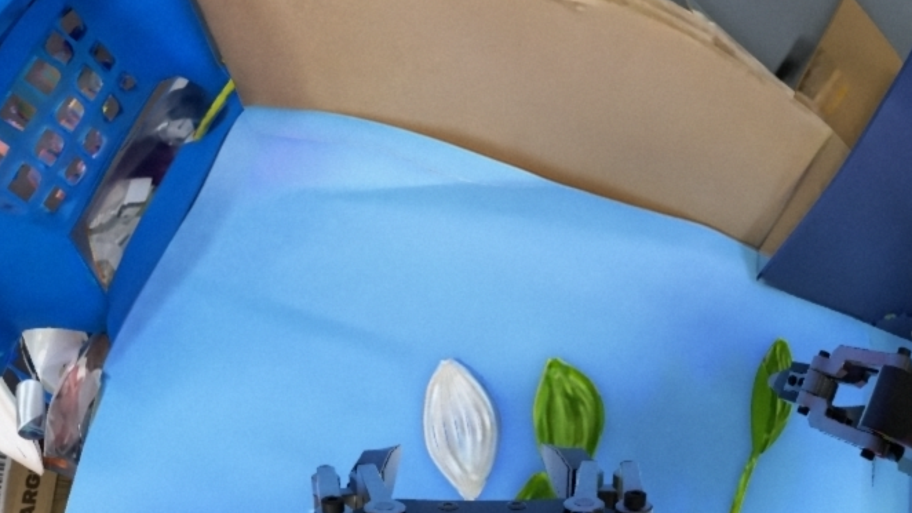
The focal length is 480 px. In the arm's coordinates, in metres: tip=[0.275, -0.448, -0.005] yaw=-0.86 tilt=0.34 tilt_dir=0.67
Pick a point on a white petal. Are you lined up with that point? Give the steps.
White petal: pixel (481, 453)
Spot straight below the gripper: (468, 451)
Offset right in the picture ~ 0.007 m
Offset up in the picture ~ -0.001 m
Picture right, in the arm's axes = (cos(yaw), sin(yaw)) = (cos(-0.86), sin(-0.86)) = (0.652, -0.758)
Picture up, in the arm's axes = (-sin(yaw), cos(yaw)) = (0.758, 0.652)
Move = offset right * picture right + offset up * picture up = 0.007 * (0.652, -0.758) + (-0.001) * (0.758, 0.652) = (0.004, -0.006) m
New position = tip + move = (0.275, -0.448) + (0.004, -0.006) = (0.279, -0.454) m
Length of the move = sqrt(0.004**2 + (-0.006)**2) = 0.007 m
Lined up (within 0.02 m)? 0.007 < 0.02, so yes
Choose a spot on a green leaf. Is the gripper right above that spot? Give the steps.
Green leaf: pixel (555, 401)
Spot straight below the gripper: (468, 451)
Offset right in the picture ~ 0.051 m
Offset up in the picture ~ 0.027 m
Picture right, in the arm's axes = (cos(yaw), sin(yaw)) = (cos(-0.86), sin(-0.86)) = (0.652, -0.758)
Picture up, in the arm's axes = (-sin(yaw), cos(yaw)) = (0.758, 0.652)
Move = offset right * picture right + offset up * picture up = 0.051 * (0.652, -0.758) + 0.027 * (0.758, 0.652) = (0.054, -0.021) m
New position = tip + move = (0.275, -0.448) + (0.054, -0.021) = (0.329, -0.469) m
Length of the move = sqrt(0.054**2 + (-0.021)**2) = 0.058 m
Lined up (within 0.02 m)? 0.058 >= 0.02, so no
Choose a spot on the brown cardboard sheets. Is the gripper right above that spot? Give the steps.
Brown cardboard sheets: pixel (438, 86)
Spot straight below the gripper: (468, 451)
Offset right in the picture ~ -0.016 m
Offset up in the picture ~ 0.217 m
Picture right, in the arm's axes = (cos(yaw), sin(yaw)) = (cos(-0.86), sin(-0.86)) = (0.652, -0.758)
Picture up, in the arm's axes = (-sin(yaw), cos(yaw)) = (0.758, 0.652)
Move = offset right * picture right + offset up * picture up = -0.016 * (0.652, -0.758) + 0.217 * (0.758, 0.652) = (0.154, 0.154) m
New position = tip + move = (0.275, -0.448) + (0.154, 0.154) = (0.429, -0.294) m
Length of the move = sqrt(0.154**2 + 0.154**2) = 0.218 m
Lined up (within 0.02 m)? 0.218 >= 0.02, so no
